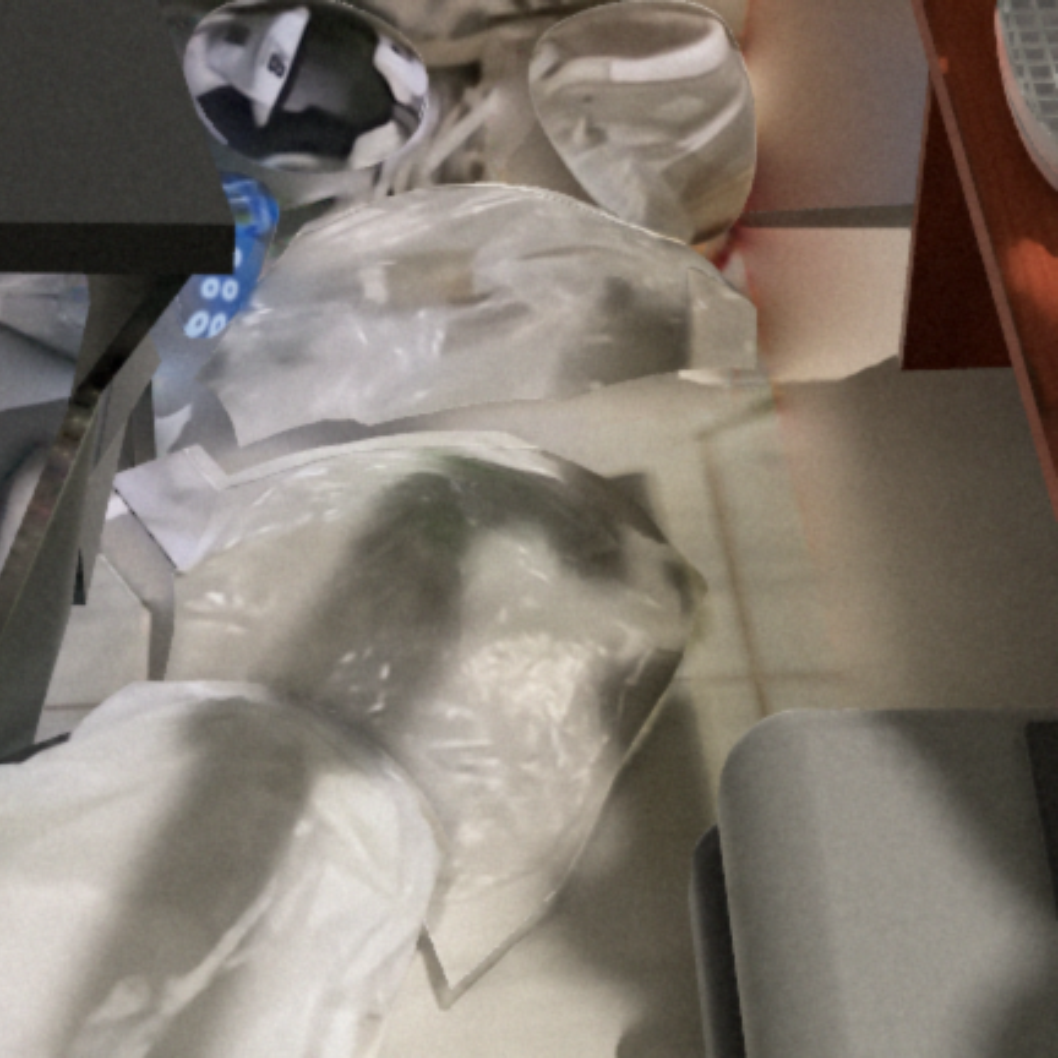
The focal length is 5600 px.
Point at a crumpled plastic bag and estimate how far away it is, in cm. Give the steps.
Pixel: (549, 292)
Opposite edges: (228, 330), (709, 264)
Span in the image = √((709 − 228)² + (330 − 264)²) = 486 px
Actual span ≈ 26.8 cm
Distance from the camera = focal length × actual span / span in the image = 5600 × 26.8 / 486 = 308.8 cm
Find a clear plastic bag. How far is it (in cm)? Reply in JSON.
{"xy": [390, 562], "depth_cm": 284.6}
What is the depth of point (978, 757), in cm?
257.2
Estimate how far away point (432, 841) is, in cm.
276.8
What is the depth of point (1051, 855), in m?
2.516
